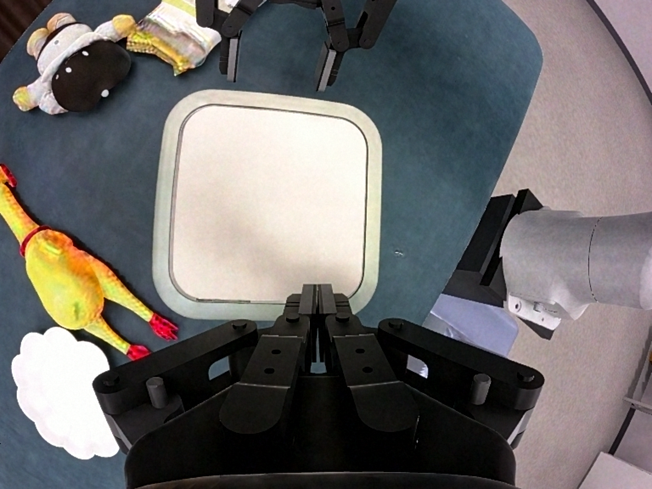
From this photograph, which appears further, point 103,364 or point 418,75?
point 418,75

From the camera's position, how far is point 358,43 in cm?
20.3

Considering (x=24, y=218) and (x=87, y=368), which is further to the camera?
(x=87, y=368)

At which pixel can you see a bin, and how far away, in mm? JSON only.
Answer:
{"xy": [278, 202], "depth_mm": 186}

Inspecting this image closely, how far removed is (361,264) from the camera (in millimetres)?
200

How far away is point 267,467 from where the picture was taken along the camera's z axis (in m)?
0.05

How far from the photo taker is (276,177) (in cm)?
18.5

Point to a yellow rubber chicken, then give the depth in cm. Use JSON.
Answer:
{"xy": [87, 282], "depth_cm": 24.7}

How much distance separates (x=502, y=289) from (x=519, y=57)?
0.43 meters

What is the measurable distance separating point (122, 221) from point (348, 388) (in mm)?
327

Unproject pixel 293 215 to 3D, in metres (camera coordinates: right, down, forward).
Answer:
(-0.019, -0.017, 0.188)

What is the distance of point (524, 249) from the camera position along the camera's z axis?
38.1cm

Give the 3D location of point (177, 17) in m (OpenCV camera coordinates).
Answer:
(-0.165, -0.251, 0.271)

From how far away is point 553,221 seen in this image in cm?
36.0

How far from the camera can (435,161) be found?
400 mm

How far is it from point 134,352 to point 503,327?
942 millimetres

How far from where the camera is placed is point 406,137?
38.8 cm

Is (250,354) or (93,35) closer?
(250,354)

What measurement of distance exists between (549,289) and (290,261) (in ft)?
1.14
